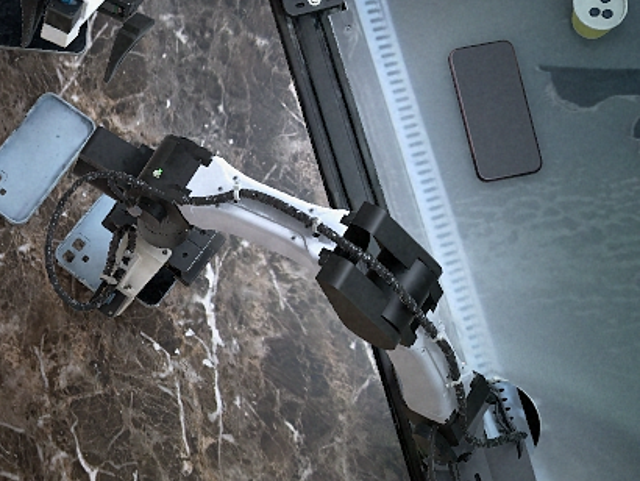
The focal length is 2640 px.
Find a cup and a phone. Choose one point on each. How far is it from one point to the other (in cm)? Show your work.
Cup: at (590, 21), depth ≈ 296.0 cm
Phone: at (498, 74), depth ≈ 298.3 cm
Difference across the image ≈ 11.5 cm
Depth difference = 298.3 - 296.0 = 2.3 cm
Straight-line distance = √(difference across the image² + depth difference²) = √(11.5² + 2.3²) = 11.7 cm
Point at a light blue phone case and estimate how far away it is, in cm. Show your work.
Pixel: (50, 149)
Opposite edges: (8, 139), (60, 179)
Apparent span = √((60 - 8)² + (179 - 139)²) = 66 px
True span ≈ 7.7 cm
Distance from the camera = focal length · true span / apparent span = 2640 · 7.7 / 66 = 308.0 cm
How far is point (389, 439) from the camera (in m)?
2.892
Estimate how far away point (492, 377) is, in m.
2.908
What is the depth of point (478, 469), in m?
2.868
